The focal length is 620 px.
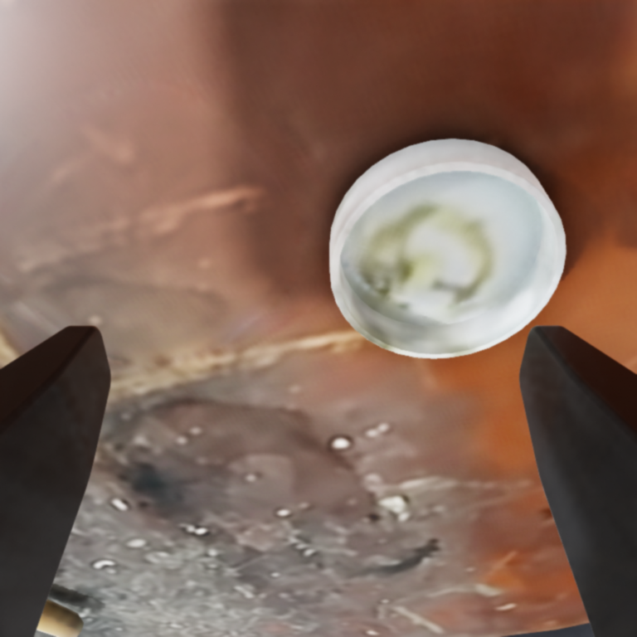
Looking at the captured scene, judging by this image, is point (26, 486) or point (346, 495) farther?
point (346, 495)

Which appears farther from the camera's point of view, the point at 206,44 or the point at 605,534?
the point at 206,44

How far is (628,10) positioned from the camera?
9.1 cm

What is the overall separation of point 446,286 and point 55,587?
158mm

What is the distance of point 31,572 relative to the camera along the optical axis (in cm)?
7.1

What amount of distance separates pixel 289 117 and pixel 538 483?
11.1 centimetres

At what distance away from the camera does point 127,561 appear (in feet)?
0.600

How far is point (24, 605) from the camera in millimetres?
70

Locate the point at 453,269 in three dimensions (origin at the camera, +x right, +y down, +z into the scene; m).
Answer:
(0.025, -0.009, 0.116)

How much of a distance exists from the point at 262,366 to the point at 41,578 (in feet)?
0.222

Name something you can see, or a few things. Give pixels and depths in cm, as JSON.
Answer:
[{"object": "white jar lid", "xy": [494, 232], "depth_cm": 11.1}]

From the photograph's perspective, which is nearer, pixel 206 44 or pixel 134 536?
pixel 206 44

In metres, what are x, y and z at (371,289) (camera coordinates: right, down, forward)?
(0.010, -0.006, 0.119)

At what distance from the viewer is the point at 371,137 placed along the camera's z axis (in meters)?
0.103

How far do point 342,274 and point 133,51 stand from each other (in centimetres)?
5.1

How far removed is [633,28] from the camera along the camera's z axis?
0.092 metres

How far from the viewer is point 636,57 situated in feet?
0.312

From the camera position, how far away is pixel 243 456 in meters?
0.152
